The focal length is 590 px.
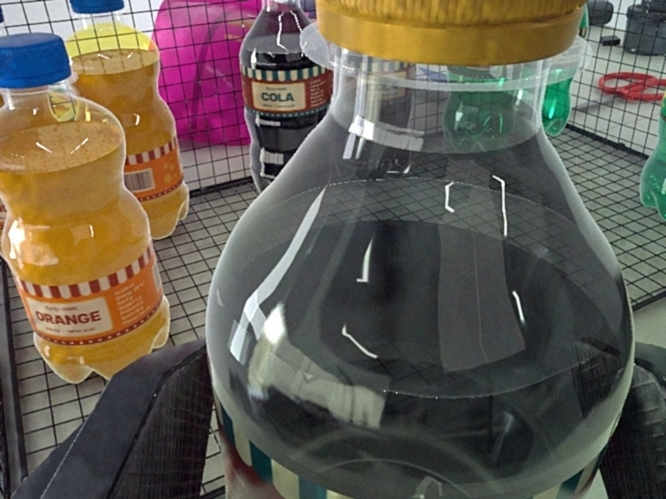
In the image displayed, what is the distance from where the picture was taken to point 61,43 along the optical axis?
22.4 cm

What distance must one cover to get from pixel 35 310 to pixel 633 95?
59.4 cm

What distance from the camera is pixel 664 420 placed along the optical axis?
0.237 ft

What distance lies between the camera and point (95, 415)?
0.231 feet

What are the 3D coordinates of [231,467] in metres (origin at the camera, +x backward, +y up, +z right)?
(-0.085, -0.032, -0.015)

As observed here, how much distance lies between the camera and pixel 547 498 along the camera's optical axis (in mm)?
69

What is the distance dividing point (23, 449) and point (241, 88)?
370mm

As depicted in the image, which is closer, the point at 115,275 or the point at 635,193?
the point at 115,275

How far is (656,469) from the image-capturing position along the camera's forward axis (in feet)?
0.245

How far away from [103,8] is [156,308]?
0.174 metres

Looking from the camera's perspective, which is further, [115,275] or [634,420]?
[115,275]

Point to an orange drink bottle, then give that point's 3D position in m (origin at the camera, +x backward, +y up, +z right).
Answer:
[65, 223], at (-0.239, 0.010, -0.108)

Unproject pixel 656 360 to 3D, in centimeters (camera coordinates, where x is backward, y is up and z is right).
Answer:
(-7.8, -1.5, 4.3)

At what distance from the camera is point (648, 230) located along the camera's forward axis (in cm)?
40.2

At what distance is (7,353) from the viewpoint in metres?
0.313

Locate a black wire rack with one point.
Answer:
[598,139]

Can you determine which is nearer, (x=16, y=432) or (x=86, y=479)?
(x=86, y=479)

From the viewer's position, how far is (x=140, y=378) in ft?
0.253

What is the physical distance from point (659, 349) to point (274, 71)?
0.333m
